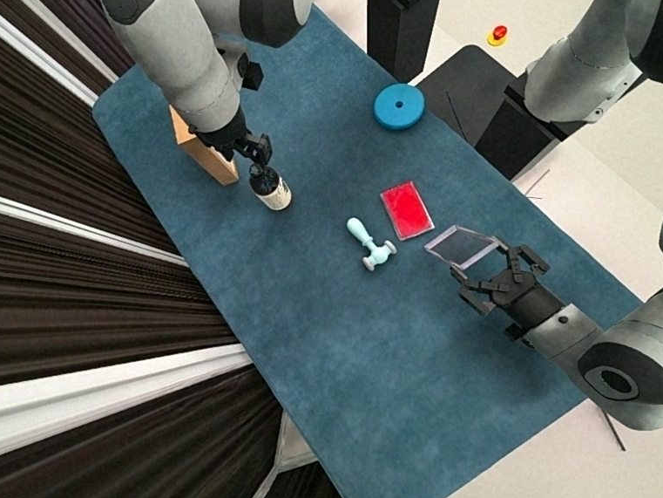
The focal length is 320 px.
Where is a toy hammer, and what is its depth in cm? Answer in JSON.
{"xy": [376, 252], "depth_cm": 71.5}
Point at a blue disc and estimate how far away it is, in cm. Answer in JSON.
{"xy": [402, 96], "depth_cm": 78.3}
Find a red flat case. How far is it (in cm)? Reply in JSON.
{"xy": [400, 206], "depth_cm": 74.6}
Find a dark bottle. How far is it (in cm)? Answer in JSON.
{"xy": [280, 193], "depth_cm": 72.0}
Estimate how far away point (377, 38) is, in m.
1.011
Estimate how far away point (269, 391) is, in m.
1.066
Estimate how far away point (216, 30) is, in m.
0.375
